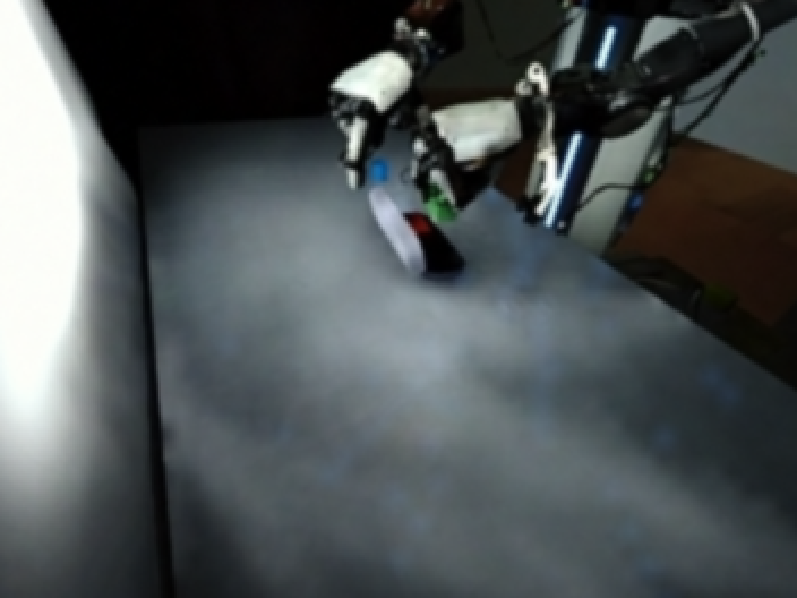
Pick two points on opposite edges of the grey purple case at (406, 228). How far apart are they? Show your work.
Physical size ≈ 17.4 cm
Endpoints: (373, 188), (450, 280)
Size in pixels = √((450 − 373)² + (280 − 188)²) = 120 px
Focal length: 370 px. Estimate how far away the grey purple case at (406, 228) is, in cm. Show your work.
Depth = focal length × physical size ÷ size in pixels = 370 × 17.4 ÷ 120 = 53.6 cm
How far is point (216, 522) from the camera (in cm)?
26.9
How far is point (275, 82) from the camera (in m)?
1.089
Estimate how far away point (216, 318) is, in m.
0.419
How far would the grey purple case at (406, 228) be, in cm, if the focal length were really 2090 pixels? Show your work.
Depth = focal length × physical size ÷ size in pixels = 2090 × 17.4 ÷ 120 = 303.1 cm
